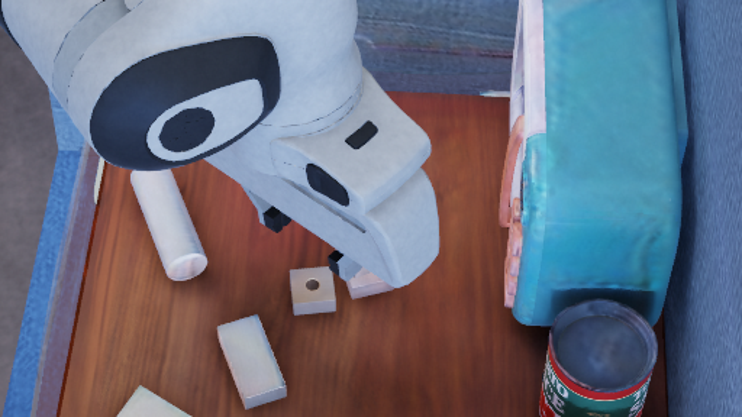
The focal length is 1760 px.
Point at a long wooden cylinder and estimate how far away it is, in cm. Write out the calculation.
Pixel: (170, 220)
Edge pixels: (149, 229), (188, 214)
Apparent size = sqrt((188 - 149)^2 + (229 - 214)^2) = 42 px
Real size ≈ 2.9 cm
Depth = focal length * real size / apparent size = 1760 * 2.9 / 42 = 121.5 cm
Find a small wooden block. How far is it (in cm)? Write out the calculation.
Pixel: (315, 288)
Edge pixels: (310, 268), (315, 312)
Apparent size = sqrt((315 - 310)^2 + (312 - 268)^2) = 44 px
Real size ≈ 3.2 cm
Depth = focal length * real size / apparent size = 1760 * 3.2 / 44 = 128.0 cm
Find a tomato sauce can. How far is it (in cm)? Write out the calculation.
Pixel: (594, 368)
Edge pixels: (546, 354), (653, 366)
Apparent size = sqrt((653 - 546)^2 + (366 - 354)^2) = 108 px
Real size ≈ 6.7 cm
Depth = focal length * real size / apparent size = 1760 * 6.7 / 108 = 109.2 cm
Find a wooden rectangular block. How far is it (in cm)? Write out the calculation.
Pixel: (236, 343)
Edge pixels: (230, 369), (273, 353)
Apparent size = sqrt((273 - 230)^2 + (369 - 353)^2) = 46 px
Real size ≈ 3.1 cm
Depth = focal length * real size / apparent size = 1760 * 3.1 / 46 = 118.6 cm
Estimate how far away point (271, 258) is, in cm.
124.8
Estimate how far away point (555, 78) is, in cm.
114.6
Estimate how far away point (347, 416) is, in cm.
117.2
